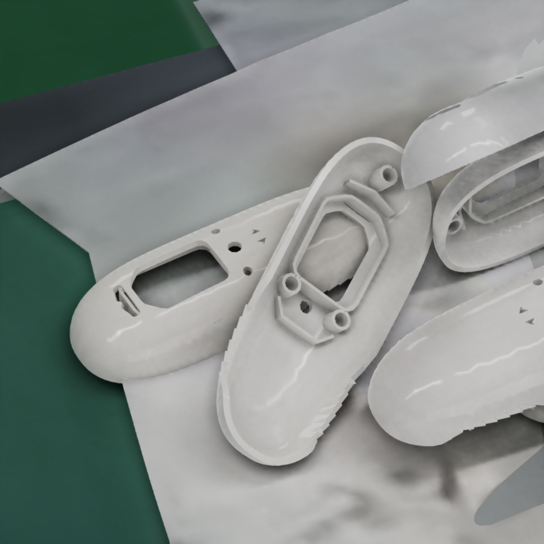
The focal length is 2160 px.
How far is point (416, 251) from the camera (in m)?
0.583
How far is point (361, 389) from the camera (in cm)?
57.1
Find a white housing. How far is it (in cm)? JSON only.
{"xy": [477, 363], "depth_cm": 53.9}
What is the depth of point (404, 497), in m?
0.549
